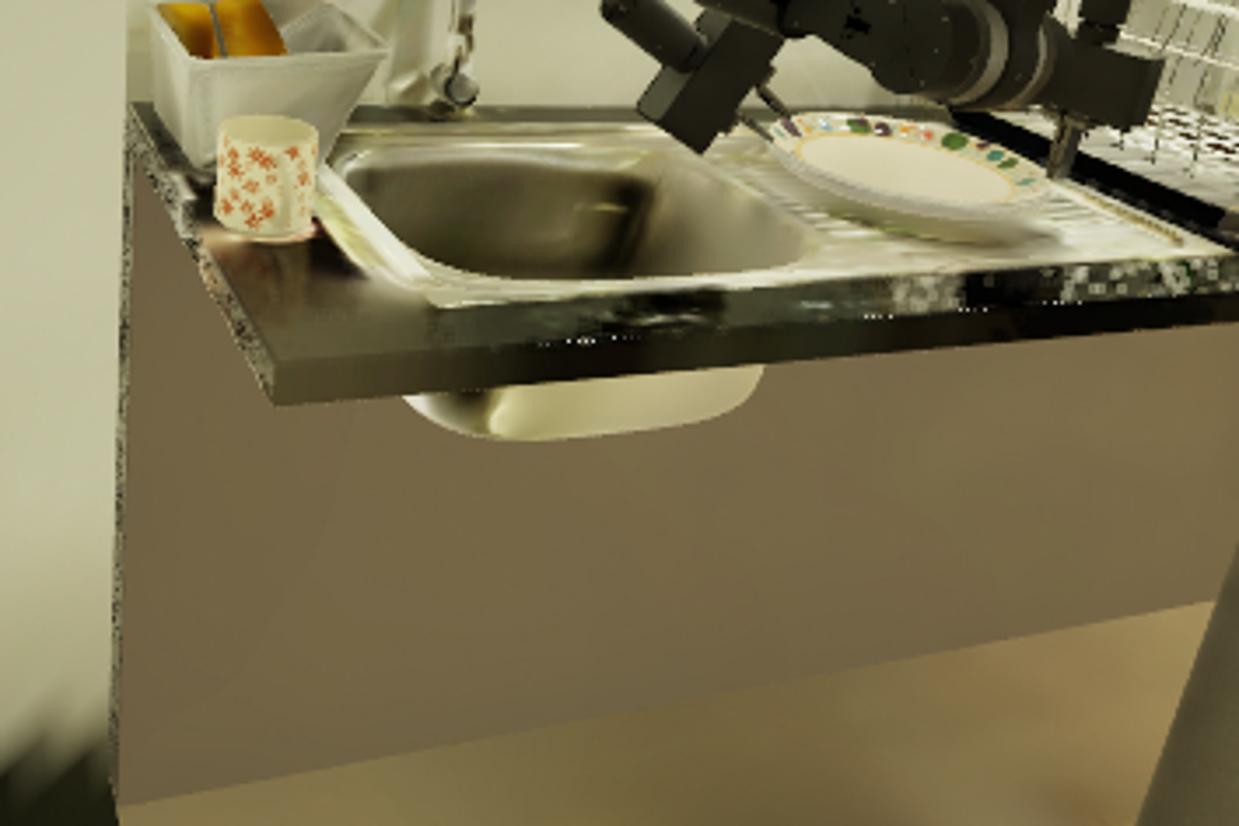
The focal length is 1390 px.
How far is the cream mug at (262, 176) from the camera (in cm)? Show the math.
Real size ≈ 7.8 cm
Edge pixels: (217, 174), (314, 179)
Size in pixels = √((314 − 217)² + (179 − 174)²) = 97 px
Depth = focal length × real size ÷ size in pixels = 1390 × 7.8 ÷ 97 = 111.8 cm
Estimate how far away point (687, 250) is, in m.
1.496
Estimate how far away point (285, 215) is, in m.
1.093
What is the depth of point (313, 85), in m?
1.232
